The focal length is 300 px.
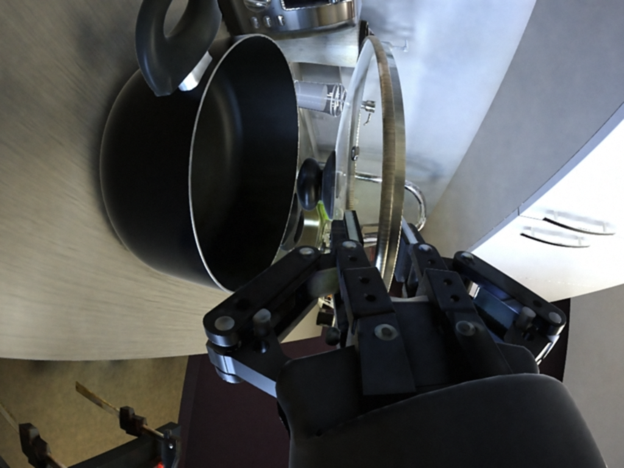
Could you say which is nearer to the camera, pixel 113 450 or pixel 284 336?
pixel 284 336

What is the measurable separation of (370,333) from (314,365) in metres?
0.018

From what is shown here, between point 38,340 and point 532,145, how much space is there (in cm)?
70.9

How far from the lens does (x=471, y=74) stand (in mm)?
581

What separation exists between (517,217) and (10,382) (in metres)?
1.662

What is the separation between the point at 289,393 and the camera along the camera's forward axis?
2.71 inches

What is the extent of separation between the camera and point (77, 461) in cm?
89.2

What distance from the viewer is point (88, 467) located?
0.777 feet

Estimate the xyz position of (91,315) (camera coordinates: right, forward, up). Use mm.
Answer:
(-190, 206, -70)

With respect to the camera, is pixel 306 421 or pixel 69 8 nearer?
pixel 306 421

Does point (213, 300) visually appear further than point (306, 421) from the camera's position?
Yes

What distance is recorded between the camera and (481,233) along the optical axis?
2.229 ft

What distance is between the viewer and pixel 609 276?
0.664 metres

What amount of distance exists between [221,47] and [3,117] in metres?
0.156

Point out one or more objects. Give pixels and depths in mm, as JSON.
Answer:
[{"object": "black cooking pot", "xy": [202, 132], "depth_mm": 336}, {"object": "clear glass pot lid", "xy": [375, 99], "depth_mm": 146}, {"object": "chrome sink faucet spout", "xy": [418, 195], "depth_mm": 875}]

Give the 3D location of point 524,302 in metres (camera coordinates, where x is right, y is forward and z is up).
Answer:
(0.082, 0.094, -0.026)

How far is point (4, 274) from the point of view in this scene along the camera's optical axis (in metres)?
0.123

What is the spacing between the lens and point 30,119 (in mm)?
127
